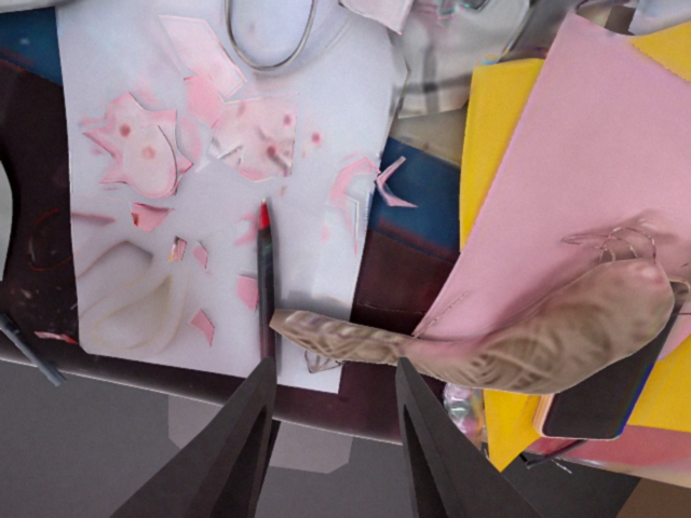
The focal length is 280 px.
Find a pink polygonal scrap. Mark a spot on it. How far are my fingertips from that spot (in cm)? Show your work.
Where the fingertips would meet: at (336, 367), depth ≈ 10.6 cm
Pink polygonal scrap: at (207, 105), depth ≈ 18.1 cm
Ahead = object depth − fingertip depth = 18.1 − 10.6 = 7.5 cm
Right of the fingertips ≈ -8.6 cm
Down from the fingertips ≈ -14.1 cm
Distance = √(ahead² + right² + down²) = √(7.5² + (-8.6)² + (-14.1)²) = 18.1 cm
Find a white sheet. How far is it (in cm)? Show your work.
Position in the image: (348, 126)
Edges: (231, 44), (231, 375)
Apparent size = 375 − 44 = 331 px
Physical size ≈ 23.3 cm
Distance = focal length × physical size ÷ apparent size = 280 × 23.3 ÷ 331 = 19.7 cm
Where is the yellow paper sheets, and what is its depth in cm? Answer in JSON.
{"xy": [507, 81], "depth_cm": 16.2}
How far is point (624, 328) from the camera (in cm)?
16.0
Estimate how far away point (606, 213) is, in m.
0.191
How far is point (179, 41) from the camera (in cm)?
17.2
